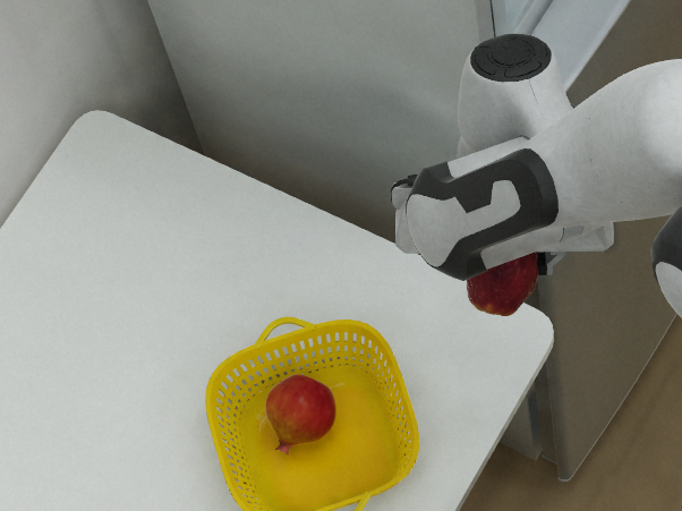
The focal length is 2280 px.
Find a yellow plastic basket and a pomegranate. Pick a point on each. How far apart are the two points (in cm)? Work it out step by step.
Yellow plastic basket: pixel (369, 443), depth ≈ 234.0 cm
Pomegranate: pixel (301, 416), depth ≈ 229.0 cm
Gap in the image plane ≈ 7.6 cm
Depth gap = 234.0 - 229.0 = 5.0 cm
Distance = √(gap in the image plane² + depth gap²) = √(7.6² + 5.0²) = 9.1 cm
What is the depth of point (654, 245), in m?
1.548
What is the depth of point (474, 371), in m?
2.365
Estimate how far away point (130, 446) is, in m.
2.376
